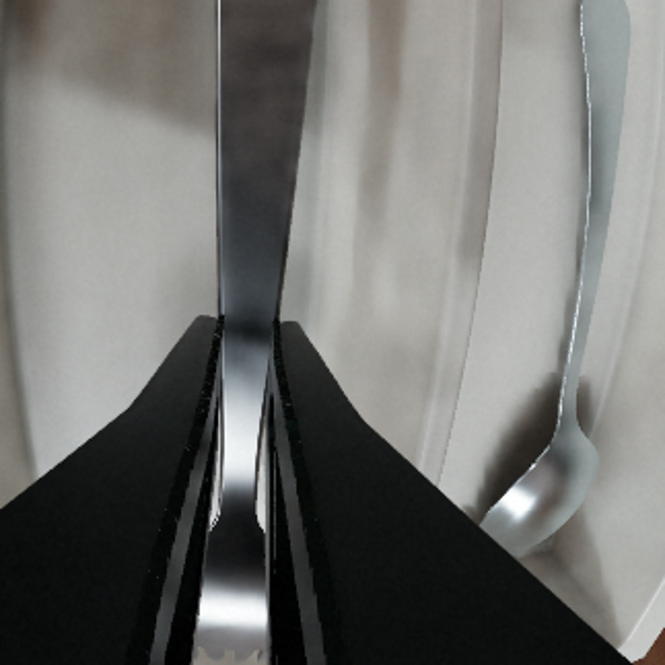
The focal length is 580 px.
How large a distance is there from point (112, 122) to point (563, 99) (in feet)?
0.38

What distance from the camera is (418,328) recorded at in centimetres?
10.6

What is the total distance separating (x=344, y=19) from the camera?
112 mm

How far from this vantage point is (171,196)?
125mm

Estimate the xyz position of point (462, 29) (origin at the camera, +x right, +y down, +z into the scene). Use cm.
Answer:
(2.2, -4.6, 8.1)

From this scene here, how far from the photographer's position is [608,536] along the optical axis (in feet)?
0.61

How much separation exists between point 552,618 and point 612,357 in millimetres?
159

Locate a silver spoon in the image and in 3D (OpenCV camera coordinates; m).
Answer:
(577,462), at (0.074, 0.042, 0.166)

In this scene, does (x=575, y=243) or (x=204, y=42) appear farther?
(x=575, y=243)

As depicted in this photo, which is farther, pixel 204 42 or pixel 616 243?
pixel 616 243

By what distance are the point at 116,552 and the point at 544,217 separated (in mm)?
141

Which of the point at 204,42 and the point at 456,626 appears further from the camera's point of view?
the point at 204,42

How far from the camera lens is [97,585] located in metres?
0.04

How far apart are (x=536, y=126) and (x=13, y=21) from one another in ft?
0.43

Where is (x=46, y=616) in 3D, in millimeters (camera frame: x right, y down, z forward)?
(-18, 20, 33)

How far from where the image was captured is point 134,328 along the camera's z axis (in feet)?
0.45

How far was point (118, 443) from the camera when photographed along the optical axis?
0.06 m

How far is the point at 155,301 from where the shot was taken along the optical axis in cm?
13.5
